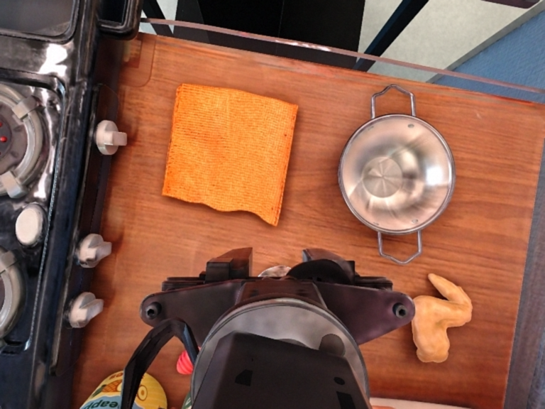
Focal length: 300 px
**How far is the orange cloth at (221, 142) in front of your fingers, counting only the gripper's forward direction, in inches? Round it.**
roughly 3 inches

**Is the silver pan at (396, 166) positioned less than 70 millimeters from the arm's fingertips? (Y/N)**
N

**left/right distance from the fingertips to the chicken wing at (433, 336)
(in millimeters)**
right 136 millimeters

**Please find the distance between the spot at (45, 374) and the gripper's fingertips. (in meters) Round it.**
roughly 0.20 meters

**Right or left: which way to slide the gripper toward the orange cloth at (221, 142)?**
left

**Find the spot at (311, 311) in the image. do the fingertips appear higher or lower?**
higher

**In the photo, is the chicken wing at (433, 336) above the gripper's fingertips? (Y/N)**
N

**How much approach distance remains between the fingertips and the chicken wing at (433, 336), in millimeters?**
roughly 78 millimeters

